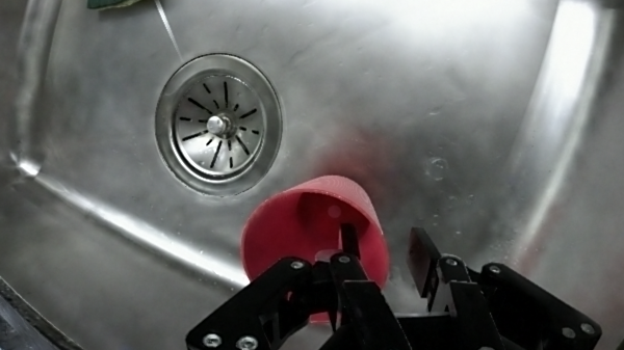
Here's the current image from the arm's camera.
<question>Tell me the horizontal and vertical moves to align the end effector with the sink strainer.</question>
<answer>4.4 in left / 2.3 in up</answer>
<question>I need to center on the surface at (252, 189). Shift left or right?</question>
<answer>left</answer>
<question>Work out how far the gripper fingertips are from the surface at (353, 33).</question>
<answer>~5.6 in</answer>
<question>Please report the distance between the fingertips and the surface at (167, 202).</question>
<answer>~7.5 in</answer>
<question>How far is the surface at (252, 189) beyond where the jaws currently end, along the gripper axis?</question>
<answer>~3.2 in</answer>
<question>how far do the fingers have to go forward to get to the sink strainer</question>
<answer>~3.6 in</answer>
